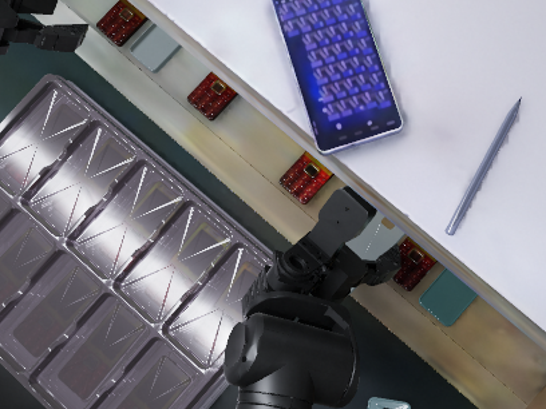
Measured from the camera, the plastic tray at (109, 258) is 1.020m away.
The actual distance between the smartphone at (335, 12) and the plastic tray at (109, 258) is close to 0.523m.
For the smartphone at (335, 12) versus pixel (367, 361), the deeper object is pixel (367, 361).
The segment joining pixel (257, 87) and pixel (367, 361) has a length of 0.487m.
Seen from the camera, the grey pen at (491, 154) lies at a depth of 0.614m.
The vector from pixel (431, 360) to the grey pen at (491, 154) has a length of 0.452m.
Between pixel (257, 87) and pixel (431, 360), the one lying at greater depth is pixel (431, 360).
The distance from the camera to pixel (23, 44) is 1.197m.
